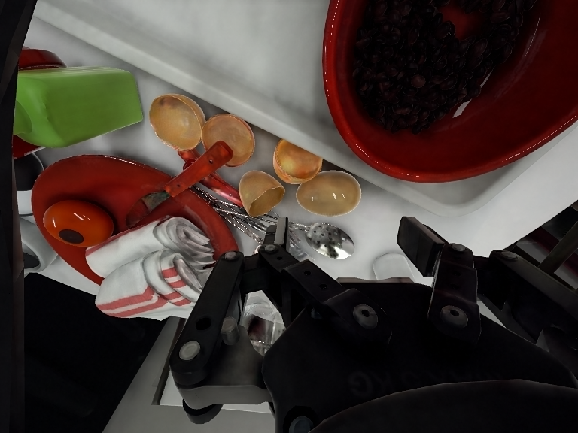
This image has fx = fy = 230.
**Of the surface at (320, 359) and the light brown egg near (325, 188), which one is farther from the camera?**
I'd go with the light brown egg near (325, 188).

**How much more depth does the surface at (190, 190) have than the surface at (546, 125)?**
It's 91 millimetres farther away.

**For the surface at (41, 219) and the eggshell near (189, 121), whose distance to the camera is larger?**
My answer is the surface at (41, 219).

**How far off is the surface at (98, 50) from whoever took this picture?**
I'd estimate 193 millimetres.

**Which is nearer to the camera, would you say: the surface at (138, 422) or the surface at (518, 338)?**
It looks like the surface at (518, 338) is nearer.

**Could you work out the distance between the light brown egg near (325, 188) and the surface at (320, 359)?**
About 156 millimetres apart.

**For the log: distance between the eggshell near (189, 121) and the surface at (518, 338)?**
Just about 255 millimetres.

